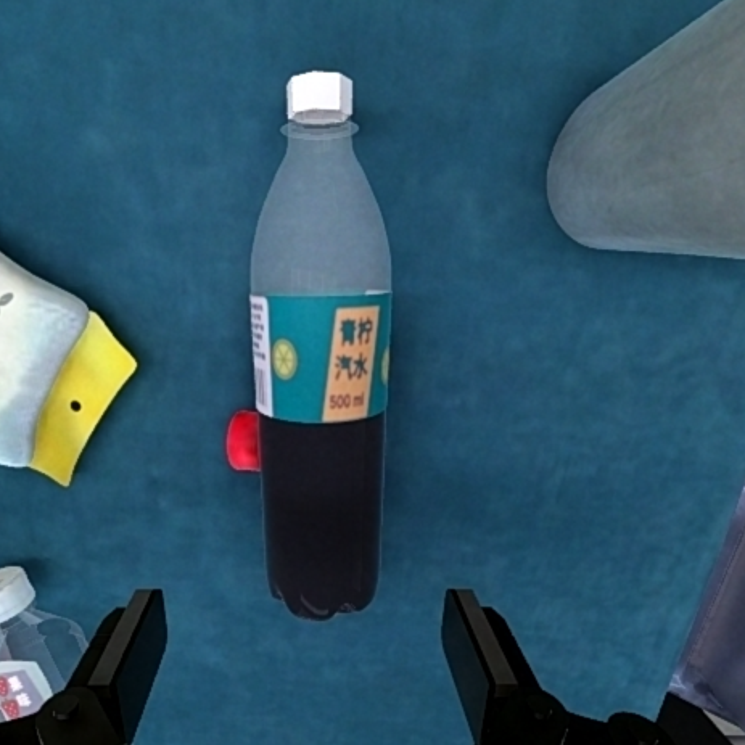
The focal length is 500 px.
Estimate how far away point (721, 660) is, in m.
0.476
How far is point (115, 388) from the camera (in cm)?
25.2
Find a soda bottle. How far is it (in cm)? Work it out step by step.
Position in the image: (309, 498)
Opposite edges: (307, 619), (329, 72)
Span in pixels = sqrt((329 - 307)^2 + (619 - 72)^2) = 547 px
Actual span: about 22.9 cm
Distance from the camera = focal length * actual span / span in pixels = 500 * 22.9 / 547 = 20.9 cm
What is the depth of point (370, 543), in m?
0.238
